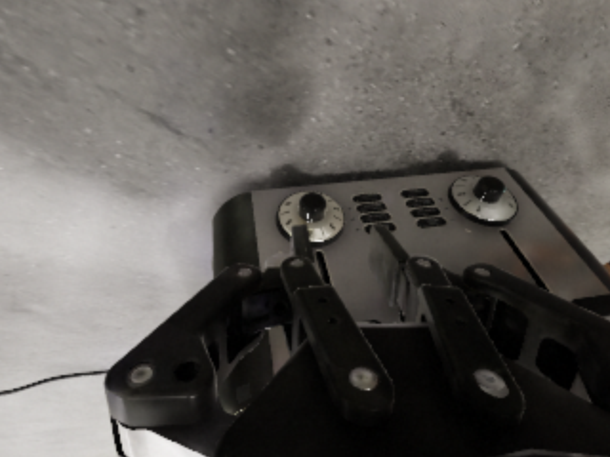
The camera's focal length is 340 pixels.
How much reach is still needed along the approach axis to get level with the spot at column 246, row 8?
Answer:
5.6 centimeters from the fingertips.
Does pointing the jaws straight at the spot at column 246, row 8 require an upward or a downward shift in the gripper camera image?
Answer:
Go up.
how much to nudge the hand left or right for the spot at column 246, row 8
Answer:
Something like 4.5 centimeters left.
